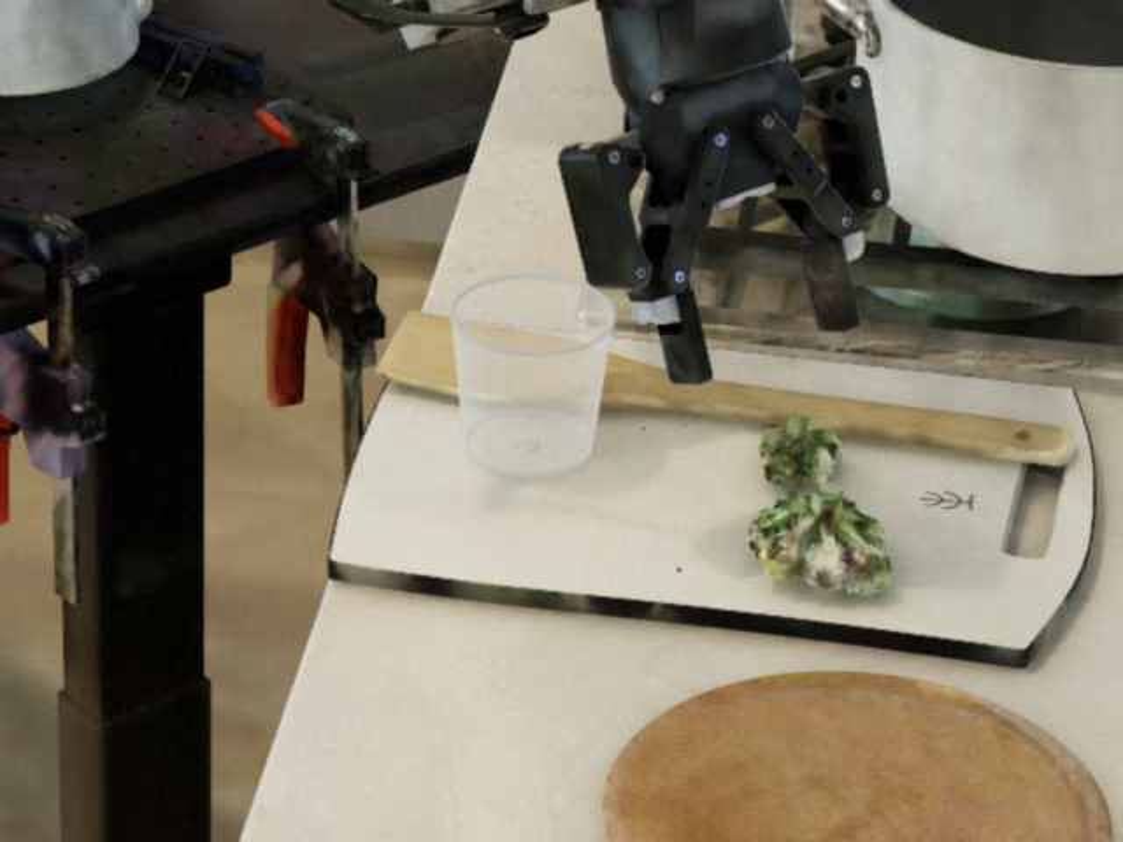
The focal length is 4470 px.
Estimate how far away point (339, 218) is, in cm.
255.0
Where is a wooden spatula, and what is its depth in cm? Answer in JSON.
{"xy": [1004, 435], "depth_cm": 190.3}
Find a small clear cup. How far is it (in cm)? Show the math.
Pixel: (532, 323)
Edges: (532, 273), (532, 476)
Apparent size = 476 - 273 = 203 px
Real size: about 8.9 cm
Depth = focal length * real size / apparent size = 4470 * 8.9 / 203 = 196.0 cm
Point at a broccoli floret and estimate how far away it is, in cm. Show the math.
Pixel: (827, 553)
Edges: (749, 533), (885, 540)
Apparent size = sqrt((885 - 749)^2 + (540 - 533)^2) = 136 px
Real size: about 5.5 cm
Depth = focal length * real size / apparent size = 4470 * 5.5 / 136 = 180.8 cm
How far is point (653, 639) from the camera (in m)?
1.79
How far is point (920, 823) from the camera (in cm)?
167.5
